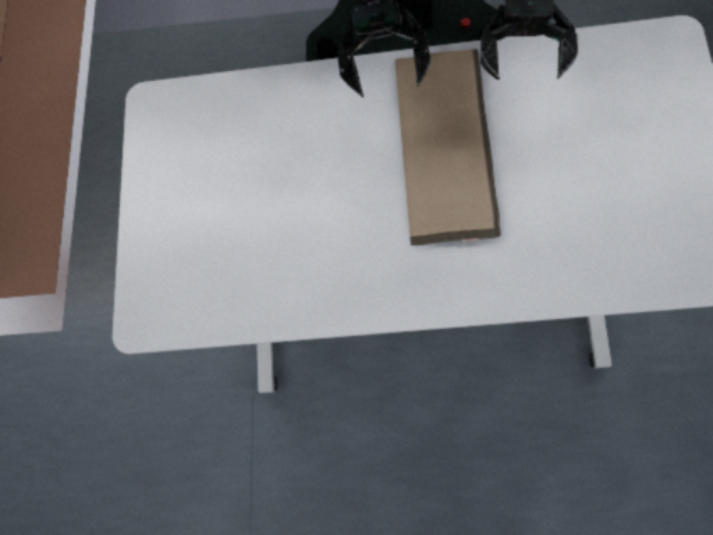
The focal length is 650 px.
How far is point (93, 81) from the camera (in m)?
2.374
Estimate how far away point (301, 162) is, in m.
1.307
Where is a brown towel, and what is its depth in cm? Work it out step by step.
Pixel: (437, 155)
Edges: (402, 151), (489, 143)
Apparent size = sqrt((489 - 402)^2 + (151 - 143)^2) = 87 px
Actual size ≈ 16.9 cm
Distance = focal length * actual size / apparent size = 650 * 16.9 / 87 = 126.3 cm
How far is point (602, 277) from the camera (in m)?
1.167
